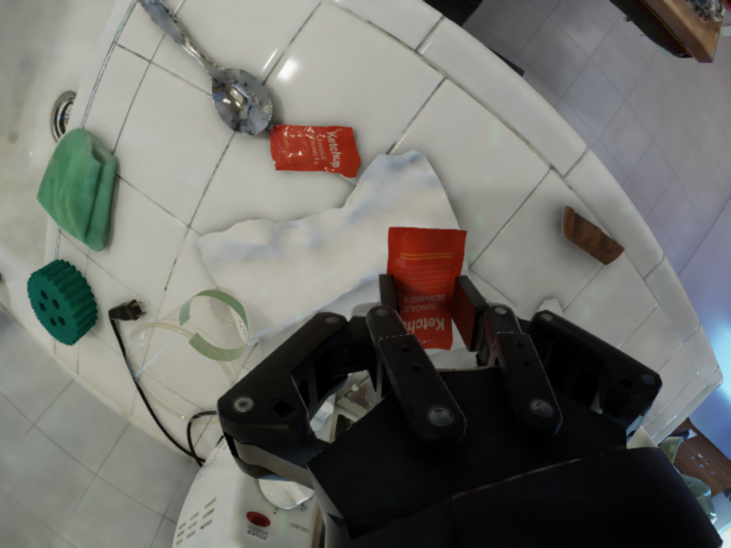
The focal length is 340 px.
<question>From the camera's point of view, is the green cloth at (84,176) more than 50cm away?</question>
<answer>no</answer>
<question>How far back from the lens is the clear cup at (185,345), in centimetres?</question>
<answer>approximately 26.9cm</answer>
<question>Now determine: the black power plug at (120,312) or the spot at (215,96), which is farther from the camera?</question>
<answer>the black power plug at (120,312)</answer>
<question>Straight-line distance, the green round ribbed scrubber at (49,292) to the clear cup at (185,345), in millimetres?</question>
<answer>approximately 207mm</answer>
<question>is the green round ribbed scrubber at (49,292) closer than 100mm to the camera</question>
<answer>no</answer>
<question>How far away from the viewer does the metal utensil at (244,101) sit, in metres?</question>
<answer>approximately 0.229m</answer>
